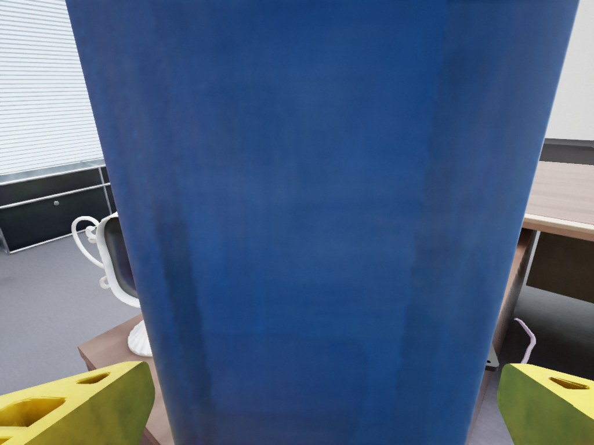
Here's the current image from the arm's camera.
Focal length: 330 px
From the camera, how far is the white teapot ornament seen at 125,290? 60.5 cm.
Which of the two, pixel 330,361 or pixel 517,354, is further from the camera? Pixel 517,354.
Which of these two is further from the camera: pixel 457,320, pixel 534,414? Pixel 534,414.
